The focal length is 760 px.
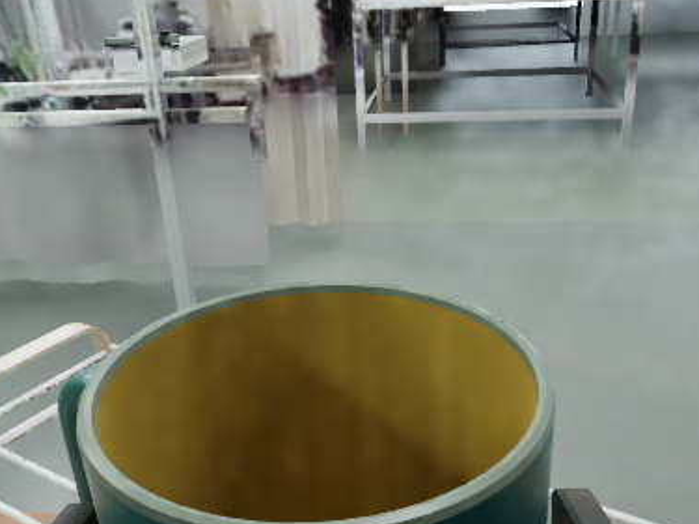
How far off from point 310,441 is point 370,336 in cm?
3.1

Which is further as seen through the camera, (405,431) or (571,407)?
(571,407)

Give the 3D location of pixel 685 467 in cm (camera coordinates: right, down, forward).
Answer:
(70.1, 43.1, 158.1)

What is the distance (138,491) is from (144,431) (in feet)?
0.151

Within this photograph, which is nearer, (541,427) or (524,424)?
(541,427)

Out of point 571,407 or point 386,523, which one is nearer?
point 386,523

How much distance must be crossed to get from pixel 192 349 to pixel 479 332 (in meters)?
0.059

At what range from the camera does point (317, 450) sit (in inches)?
6.97

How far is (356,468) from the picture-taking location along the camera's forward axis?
0.179m

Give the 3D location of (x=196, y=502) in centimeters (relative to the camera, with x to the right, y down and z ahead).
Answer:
(-3.4, 5.3, 16.4)

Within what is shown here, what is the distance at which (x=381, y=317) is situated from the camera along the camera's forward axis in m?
0.162

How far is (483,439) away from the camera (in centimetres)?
15.3

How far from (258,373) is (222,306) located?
0.019 metres

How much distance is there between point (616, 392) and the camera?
185.0 cm

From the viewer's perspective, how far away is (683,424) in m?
1.719

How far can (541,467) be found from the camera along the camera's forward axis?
111 mm

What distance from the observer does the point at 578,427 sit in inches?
67.88
